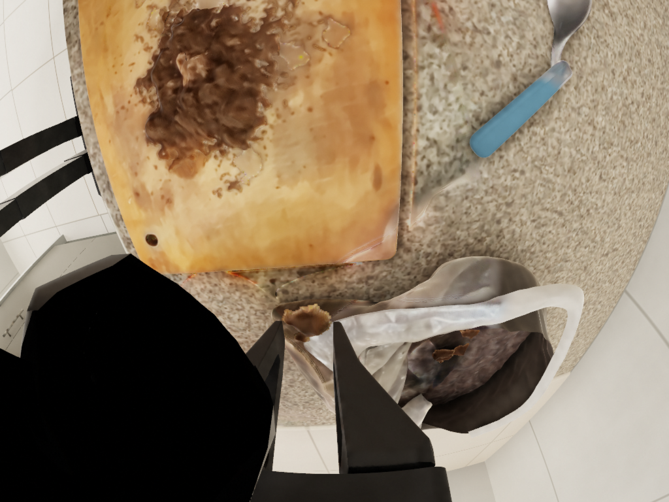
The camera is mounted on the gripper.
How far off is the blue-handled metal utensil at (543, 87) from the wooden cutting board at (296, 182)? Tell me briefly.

Best guess: 18.5 centimetres.

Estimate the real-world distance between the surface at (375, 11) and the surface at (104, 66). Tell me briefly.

17.8 centimetres

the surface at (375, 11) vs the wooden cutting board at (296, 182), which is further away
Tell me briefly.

I'd go with the wooden cutting board at (296, 182).

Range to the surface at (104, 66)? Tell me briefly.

12.8 centimetres from the camera.

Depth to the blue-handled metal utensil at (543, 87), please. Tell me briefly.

The blue-handled metal utensil at (543, 87) sits about 14.4 centimetres away.

